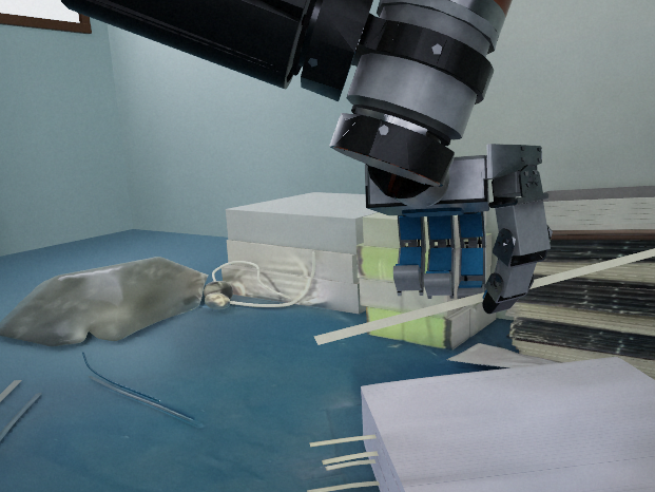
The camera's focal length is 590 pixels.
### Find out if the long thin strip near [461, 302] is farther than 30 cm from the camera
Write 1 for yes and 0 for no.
1

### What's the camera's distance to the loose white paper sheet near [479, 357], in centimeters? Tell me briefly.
The camera is 111.3 cm from the loose white paper sheet near [479, 357].

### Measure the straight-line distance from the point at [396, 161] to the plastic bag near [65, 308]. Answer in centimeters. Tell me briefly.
130.9 cm or so.

